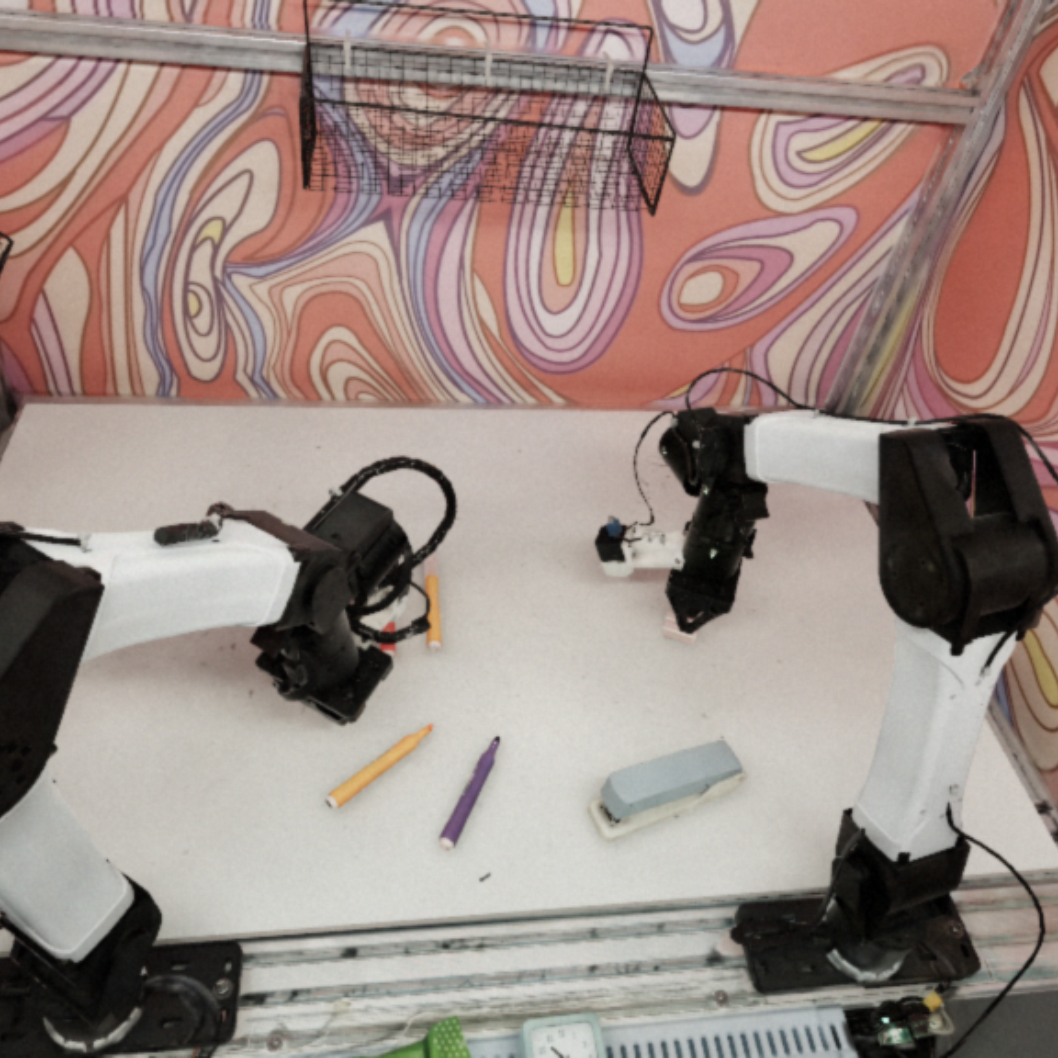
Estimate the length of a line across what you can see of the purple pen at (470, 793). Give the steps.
Actual size ≈ 12.2 cm
Endpoints: (442, 850), (499, 736)
Size in pixels = √((499 − 442)² + (850 − 736)²) = 127 px
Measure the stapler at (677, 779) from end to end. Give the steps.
Actual size ≈ 14.9 cm
Endpoints: (589, 816), (736, 756)
Size in pixels = √((736 − 589)² + (816 − 756)²) = 159 px
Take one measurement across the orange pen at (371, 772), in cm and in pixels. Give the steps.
Actual size ≈ 12.3 cm
Endpoints: (328, 804), (433, 727)
Size in pixels = √((433 − 328)² + (804 − 727)²) = 130 px
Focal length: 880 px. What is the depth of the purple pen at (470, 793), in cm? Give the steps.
Depth = focal length × actual size ÷ size in pixels = 880 × 12.2 ÷ 127 = 84.5 cm
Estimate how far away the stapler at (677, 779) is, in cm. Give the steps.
Depth = focal length × actual size ÷ size in pixels = 880 × 14.9 ÷ 159 = 82.5 cm
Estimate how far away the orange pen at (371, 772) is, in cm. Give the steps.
Depth = focal length × actual size ÷ size in pixels = 880 × 12.3 ÷ 130 = 83.3 cm
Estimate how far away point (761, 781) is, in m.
0.87
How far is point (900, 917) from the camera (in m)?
0.69
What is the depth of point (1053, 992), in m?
0.76
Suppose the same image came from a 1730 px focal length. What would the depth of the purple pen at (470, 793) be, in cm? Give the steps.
Depth = focal length × actual size ÷ size in pixels = 1730 × 12.2 ÷ 127 = 166.2 cm
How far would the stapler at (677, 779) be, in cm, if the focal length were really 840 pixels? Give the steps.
Depth = focal length × actual size ÷ size in pixels = 840 × 14.9 ÷ 159 = 78.7 cm
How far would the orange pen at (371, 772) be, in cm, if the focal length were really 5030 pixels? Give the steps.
Depth = focal length × actual size ÷ size in pixels = 5030 × 12.3 ÷ 130 = 475.9 cm
